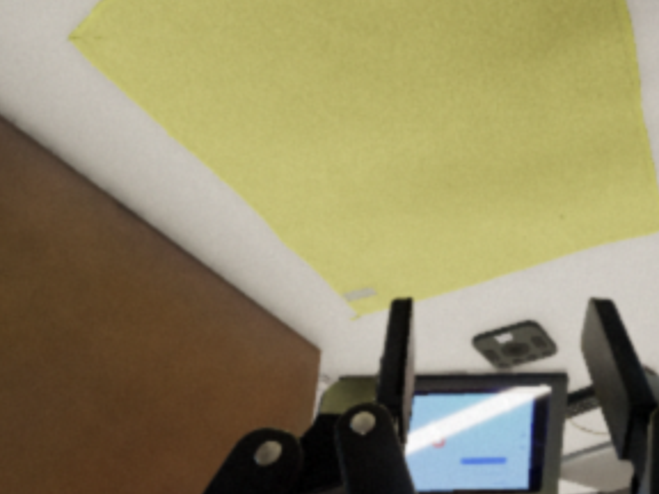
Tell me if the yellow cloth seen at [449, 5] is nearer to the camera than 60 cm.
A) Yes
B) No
A)
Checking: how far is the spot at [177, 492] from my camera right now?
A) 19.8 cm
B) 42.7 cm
B)
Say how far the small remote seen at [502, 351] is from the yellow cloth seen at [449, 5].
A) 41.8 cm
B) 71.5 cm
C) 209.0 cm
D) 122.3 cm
A)
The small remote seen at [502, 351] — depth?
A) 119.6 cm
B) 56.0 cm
B)
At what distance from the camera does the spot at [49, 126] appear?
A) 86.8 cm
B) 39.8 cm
B)
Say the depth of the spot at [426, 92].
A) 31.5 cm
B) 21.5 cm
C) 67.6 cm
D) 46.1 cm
A)
